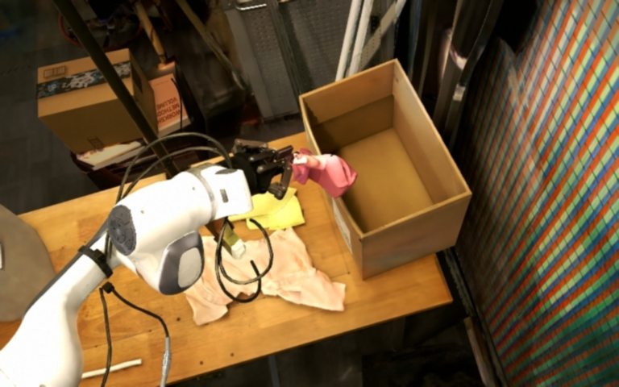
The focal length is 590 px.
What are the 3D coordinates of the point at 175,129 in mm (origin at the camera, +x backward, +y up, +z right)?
(-2209, 242, -506)

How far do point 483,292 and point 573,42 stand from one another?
3.923 ft

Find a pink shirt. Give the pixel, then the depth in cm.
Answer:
(325, 172), 109.5 cm

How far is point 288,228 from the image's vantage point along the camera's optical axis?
62.48 inches

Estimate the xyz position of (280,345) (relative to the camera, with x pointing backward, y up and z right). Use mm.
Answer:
(-1463, -380, -74)

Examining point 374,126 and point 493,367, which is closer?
point 374,126

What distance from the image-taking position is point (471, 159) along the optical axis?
6.170 feet

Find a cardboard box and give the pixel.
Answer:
(351,122)

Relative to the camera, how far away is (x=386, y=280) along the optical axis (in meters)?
1.51

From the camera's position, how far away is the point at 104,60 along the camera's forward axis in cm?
120.6

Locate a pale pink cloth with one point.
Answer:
(297,272)

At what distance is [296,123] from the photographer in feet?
9.18

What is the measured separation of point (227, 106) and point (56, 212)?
4.333 ft

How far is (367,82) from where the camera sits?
145.0cm

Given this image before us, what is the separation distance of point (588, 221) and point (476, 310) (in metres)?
1.12

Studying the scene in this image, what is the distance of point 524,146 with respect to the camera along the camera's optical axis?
1.42m

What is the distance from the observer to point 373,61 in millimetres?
2398

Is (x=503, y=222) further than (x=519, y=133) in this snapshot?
Yes

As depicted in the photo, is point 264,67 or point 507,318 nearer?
point 507,318

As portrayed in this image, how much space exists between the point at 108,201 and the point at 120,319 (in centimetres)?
35.7
